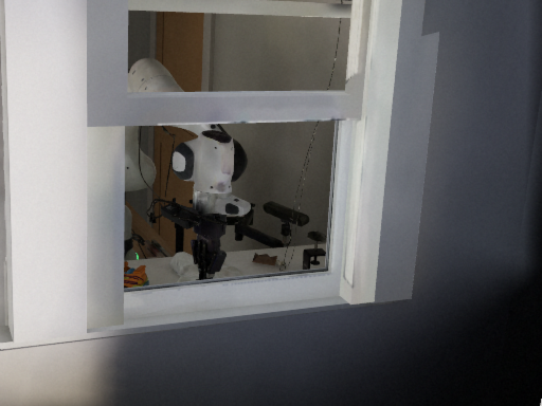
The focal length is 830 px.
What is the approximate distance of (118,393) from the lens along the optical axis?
5.458ft

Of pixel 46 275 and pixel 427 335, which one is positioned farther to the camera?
pixel 427 335

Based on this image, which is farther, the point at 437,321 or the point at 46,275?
the point at 437,321

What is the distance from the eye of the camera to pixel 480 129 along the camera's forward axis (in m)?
1.831

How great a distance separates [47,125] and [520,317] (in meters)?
1.235

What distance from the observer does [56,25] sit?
4.676ft

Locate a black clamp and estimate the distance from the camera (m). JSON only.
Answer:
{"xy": [318, 237], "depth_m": 2.134}

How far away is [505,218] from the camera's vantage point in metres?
1.932

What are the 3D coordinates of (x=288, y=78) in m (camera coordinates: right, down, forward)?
(0.066, -0.468, 3.120)

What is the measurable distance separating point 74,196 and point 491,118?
36.30 inches

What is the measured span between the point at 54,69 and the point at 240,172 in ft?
2.089

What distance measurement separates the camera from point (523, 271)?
6.564 ft

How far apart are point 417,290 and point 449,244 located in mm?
126

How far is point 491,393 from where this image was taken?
207.5 centimetres

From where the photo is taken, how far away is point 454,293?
1.935 m

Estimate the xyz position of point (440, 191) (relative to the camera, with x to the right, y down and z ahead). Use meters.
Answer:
(0.376, -0.025, 1.837)

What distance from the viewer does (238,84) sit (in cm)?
359.8

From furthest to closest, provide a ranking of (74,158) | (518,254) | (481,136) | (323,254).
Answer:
(323,254) > (518,254) > (481,136) > (74,158)
